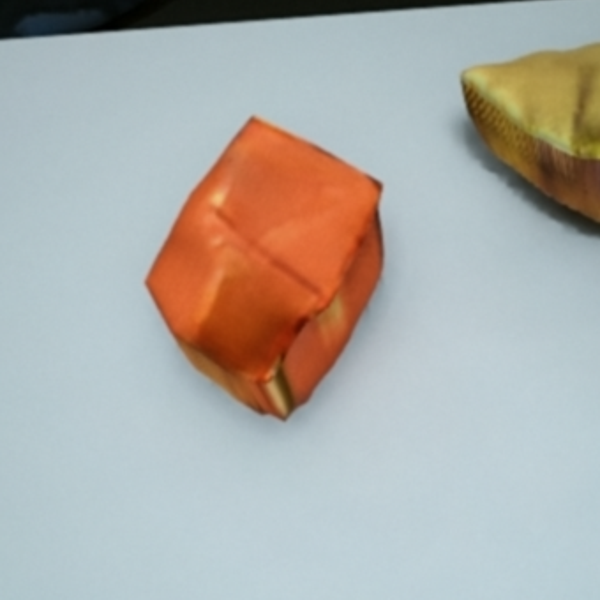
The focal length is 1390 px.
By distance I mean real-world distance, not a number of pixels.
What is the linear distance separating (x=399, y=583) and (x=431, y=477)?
4.0cm

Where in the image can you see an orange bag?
(286, 249)

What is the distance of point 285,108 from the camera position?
1.916 ft

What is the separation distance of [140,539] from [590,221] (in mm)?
206

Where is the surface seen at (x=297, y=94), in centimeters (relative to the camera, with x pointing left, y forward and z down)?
(0.1, 58.6, -8.5)

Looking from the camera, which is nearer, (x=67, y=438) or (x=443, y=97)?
(x=67, y=438)

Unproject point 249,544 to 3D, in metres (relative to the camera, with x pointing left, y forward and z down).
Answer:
(0.018, 0.491, 0.087)

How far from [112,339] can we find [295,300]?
109 mm

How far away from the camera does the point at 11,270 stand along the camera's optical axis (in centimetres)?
57.1

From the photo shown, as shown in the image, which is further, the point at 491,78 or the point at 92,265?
the point at 92,265

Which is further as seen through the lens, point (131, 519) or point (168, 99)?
point (168, 99)

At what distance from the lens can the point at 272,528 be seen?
49.2cm

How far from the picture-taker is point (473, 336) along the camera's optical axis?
0.514m

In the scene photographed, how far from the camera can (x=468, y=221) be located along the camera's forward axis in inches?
21.22

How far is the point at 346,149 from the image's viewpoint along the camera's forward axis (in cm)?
56.8

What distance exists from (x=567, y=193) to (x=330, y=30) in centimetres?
15.3

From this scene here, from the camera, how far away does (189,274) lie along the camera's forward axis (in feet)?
1.624

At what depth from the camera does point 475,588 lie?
466mm
